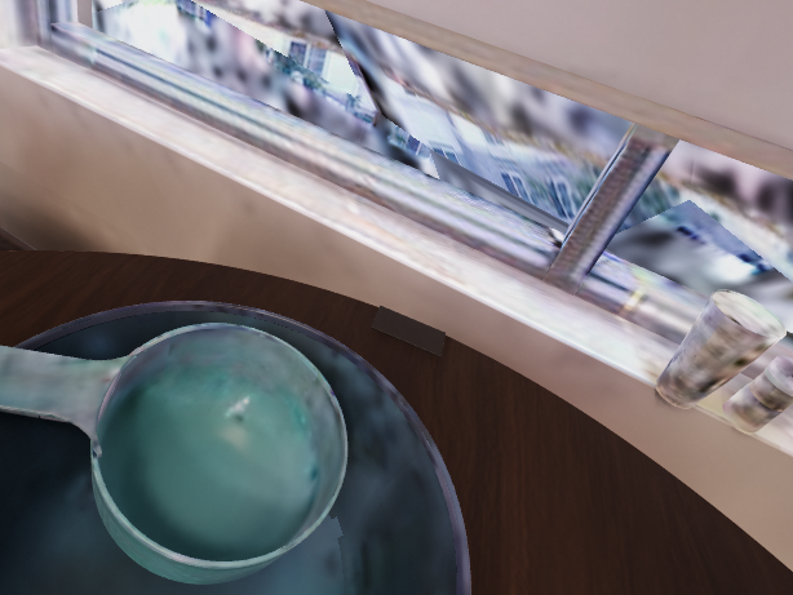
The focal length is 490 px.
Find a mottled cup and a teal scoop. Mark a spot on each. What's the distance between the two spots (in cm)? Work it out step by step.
Mottled cup: pixel (690, 377), depth: about 63.2 cm
Teal scoop: pixel (168, 458), depth: about 21.1 cm
Difference across the image: about 53.6 cm
Depth difference = 63.2 - 21.1 = 42.1 cm
Distance = sqrt(difference across the image^2 + depth difference^2) = sqrt(53.6^2 + 42.1^2) = 68.2 cm
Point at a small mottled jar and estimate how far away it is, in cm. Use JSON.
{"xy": [766, 402], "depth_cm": 62.1}
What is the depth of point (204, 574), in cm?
14.9
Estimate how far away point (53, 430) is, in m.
0.190
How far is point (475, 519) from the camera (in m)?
0.237
